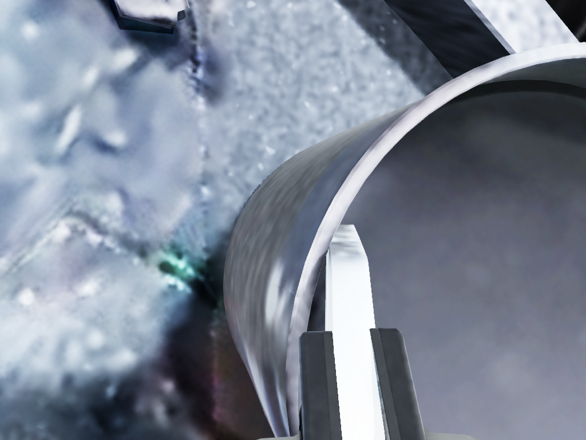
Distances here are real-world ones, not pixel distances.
**So how far is pixel x=483, y=188 from pixel x=406, y=156?**
roughly 3.1 cm

**From where this photo was taken, how far away is pixel x=272, y=258?**
About 20.7 cm.

**what's the real distance pixel x=492, y=412 to pixel x=272, y=258**
Around 9.5 cm, point to point.

**Say the depth of pixel x=406, y=156.**
The camera is 19.9 cm from pixel x=406, y=156.

**If you measured straight from pixel x=519, y=217 to pixel x=394, y=271 with a ruler, what would you get?**
Around 5.2 cm.

**If I'm looking through this camera, how far away is pixel x=539, y=168?**
The camera is 21.2 cm from pixel x=539, y=168.

**the depth at pixel x=394, y=271?**
That's 19.8 cm.

**What's the distance to pixel x=483, y=188 from the camera position?**
Looks like 20.6 cm.

